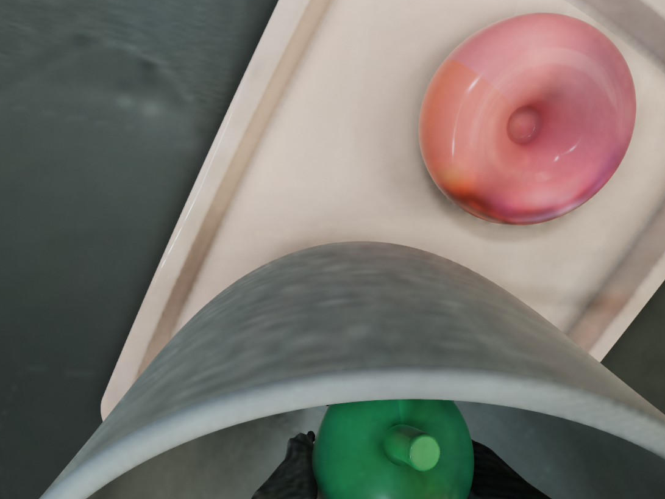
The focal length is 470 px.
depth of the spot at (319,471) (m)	0.08
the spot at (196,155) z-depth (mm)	154
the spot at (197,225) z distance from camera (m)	0.15
